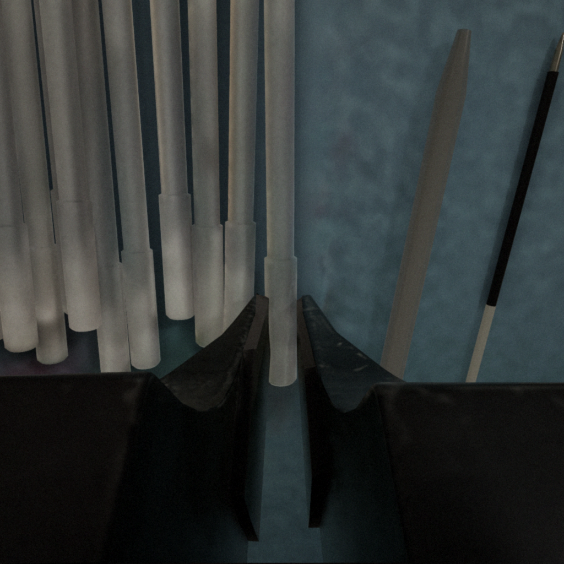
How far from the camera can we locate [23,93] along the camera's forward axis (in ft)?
0.454

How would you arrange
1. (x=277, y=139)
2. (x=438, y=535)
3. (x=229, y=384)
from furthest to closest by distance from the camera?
(x=277, y=139) > (x=229, y=384) > (x=438, y=535)

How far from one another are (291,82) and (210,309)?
0.074m

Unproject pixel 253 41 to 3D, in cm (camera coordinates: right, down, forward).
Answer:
(-0.8, -7.0, 13.3)

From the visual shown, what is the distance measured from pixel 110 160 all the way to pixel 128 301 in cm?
4.6

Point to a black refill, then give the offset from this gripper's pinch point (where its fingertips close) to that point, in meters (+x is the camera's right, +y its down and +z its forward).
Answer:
(549, 83), offset (0.082, -0.063, -0.003)

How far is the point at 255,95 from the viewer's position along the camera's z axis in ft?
0.454

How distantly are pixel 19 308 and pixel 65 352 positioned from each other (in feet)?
0.079

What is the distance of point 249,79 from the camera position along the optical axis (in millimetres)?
135

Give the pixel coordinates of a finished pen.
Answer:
(280, 175)

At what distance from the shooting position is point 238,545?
92mm

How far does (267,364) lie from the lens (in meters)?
0.135

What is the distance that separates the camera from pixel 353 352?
0.092 metres

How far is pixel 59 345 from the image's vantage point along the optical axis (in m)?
0.161

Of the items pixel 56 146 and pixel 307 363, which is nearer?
pixel 307 363

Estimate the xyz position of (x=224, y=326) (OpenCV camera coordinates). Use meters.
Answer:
(-0.020, 0.015, 0.158)

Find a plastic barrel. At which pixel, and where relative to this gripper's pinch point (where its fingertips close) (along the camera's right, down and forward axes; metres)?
(444, 109), offset (0.049, -0.055, -0.005)

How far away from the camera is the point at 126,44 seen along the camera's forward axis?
13.5 centimetres

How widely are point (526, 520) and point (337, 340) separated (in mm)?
73

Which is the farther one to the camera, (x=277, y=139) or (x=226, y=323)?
(x=226, y=323)
